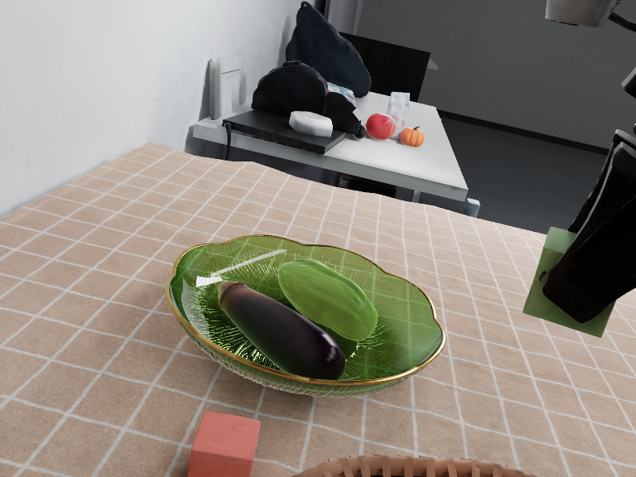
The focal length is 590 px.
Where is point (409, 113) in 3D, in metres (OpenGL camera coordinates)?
(0.317, 0.432, -2.033)

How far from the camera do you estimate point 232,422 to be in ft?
1.168

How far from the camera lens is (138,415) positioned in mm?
394

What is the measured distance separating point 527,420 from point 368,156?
35.38 inches

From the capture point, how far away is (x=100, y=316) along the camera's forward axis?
49.2 cm

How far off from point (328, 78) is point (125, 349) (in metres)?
1.770

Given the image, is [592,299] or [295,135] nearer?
[592,299]

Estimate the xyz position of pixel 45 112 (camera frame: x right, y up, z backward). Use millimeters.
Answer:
(-322, 149, -693)

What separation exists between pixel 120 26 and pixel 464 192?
0.744 m

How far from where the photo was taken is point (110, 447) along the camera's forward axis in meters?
0.363

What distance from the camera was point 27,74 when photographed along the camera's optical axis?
64.1cm

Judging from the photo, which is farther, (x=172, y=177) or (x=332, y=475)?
(x=172, y=177)

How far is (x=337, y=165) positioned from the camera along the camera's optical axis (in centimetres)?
125.1

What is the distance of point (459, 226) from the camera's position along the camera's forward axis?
3.016ft

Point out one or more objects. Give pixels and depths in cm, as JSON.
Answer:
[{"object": "laptop", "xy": [262, 121], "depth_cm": 132.8}, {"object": "green cucumber", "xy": [349, 311], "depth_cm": 49.7}, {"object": "black cap", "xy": [307, 84], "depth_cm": 139.0}, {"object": "purple eggplant", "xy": [321, 354], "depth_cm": 43.0}]

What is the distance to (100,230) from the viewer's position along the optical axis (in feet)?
2.102

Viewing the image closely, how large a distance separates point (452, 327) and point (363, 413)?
0.635 feet

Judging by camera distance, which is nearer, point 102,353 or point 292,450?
point 292,450
